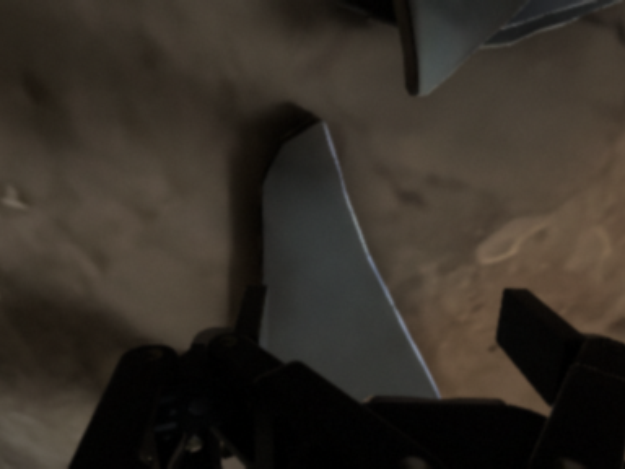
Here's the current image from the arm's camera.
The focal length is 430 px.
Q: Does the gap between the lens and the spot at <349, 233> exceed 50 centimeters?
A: no
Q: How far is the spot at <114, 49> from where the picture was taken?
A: The depth is 20.6 centimeters.
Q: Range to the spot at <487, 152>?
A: The depth is 23.4 centimeters.
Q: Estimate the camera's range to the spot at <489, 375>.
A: About 30.0 centimeters.
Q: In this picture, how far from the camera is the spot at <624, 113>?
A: Estimated at 22.7 centimeters.
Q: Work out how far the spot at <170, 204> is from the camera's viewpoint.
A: It's 24.1 centimeters away.
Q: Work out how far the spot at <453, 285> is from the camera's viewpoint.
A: 26.9 centimeters or so.
